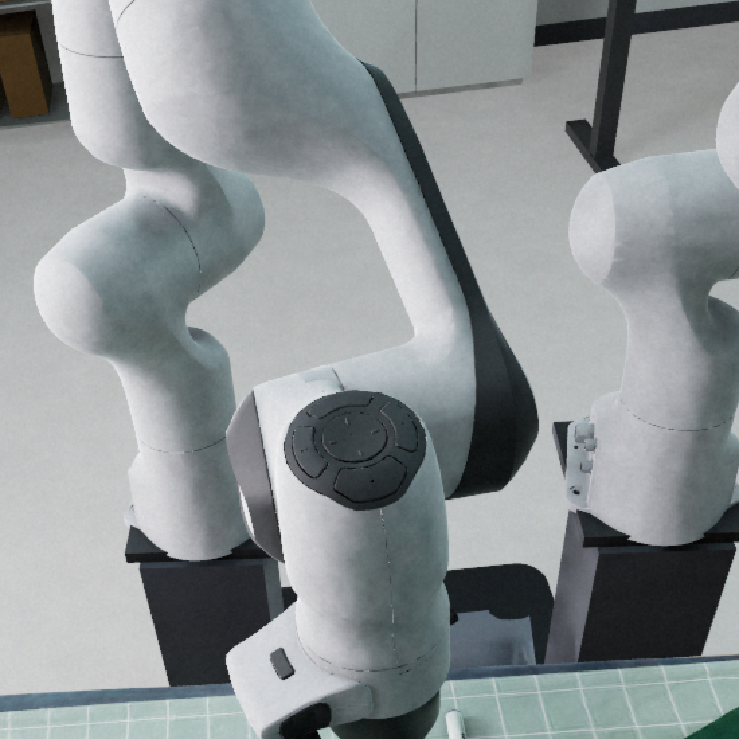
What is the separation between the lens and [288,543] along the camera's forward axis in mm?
491

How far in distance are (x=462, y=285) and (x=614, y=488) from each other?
0.55 meters

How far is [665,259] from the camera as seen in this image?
883 millimetres

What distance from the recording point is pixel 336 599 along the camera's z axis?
486 millimetres

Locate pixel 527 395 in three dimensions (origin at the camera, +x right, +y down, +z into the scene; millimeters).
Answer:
(88, 17, 578)

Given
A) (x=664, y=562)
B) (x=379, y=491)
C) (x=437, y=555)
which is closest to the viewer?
(x=379, y=491)

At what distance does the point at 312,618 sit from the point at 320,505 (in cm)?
9.2

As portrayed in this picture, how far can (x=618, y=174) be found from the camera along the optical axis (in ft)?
2.93

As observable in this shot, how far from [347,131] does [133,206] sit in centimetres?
36.5

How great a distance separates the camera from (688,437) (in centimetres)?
99.7

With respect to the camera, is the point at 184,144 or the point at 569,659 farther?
the point at 569,659

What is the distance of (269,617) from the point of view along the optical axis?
110.8cm

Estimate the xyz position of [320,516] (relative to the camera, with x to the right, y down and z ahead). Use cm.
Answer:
(-2.3, 7.0, 46.2)

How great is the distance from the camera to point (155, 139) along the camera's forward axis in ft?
2.65

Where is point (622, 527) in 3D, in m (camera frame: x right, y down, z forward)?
(0.267, 0.170, 1.067)

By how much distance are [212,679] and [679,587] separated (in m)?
0.55

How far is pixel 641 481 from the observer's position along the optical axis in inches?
40.88

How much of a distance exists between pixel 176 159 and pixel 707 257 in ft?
1.47

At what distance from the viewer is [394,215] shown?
58.5 cm

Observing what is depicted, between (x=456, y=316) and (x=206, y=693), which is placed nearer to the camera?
(x=456, y=316)

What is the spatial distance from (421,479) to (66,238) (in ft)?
1.65

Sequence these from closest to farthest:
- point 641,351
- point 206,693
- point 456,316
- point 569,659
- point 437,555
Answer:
point 437,555, point 456,316, point 206,693, point 641,351, point 569,659

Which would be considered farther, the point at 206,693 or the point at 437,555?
the point at 206,693
